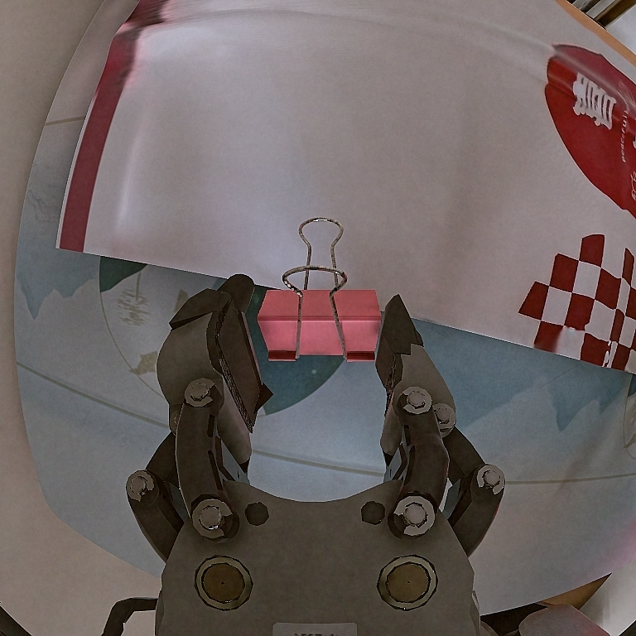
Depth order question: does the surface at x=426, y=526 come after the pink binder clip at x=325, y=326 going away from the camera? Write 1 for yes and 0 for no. 0
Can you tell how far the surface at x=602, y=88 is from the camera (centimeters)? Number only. 17.8
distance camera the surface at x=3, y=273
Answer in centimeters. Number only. 25.2
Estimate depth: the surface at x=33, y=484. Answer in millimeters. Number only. 304
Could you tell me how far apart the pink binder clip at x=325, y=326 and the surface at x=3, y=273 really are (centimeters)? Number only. 40.1
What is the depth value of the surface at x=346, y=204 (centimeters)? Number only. 23.0
